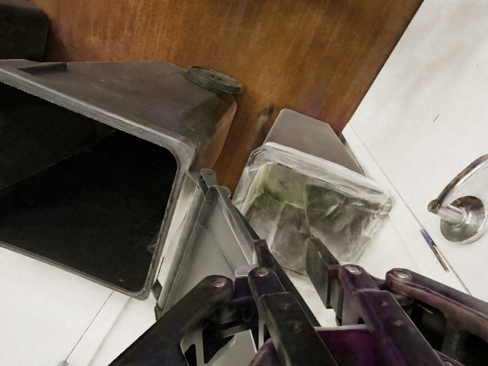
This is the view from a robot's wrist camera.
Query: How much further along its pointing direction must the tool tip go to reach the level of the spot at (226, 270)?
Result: 27.3 centimetres
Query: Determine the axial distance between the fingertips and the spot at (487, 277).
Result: 20.7 centimetres
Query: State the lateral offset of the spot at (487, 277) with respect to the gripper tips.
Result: 34.7 centimetres to the right
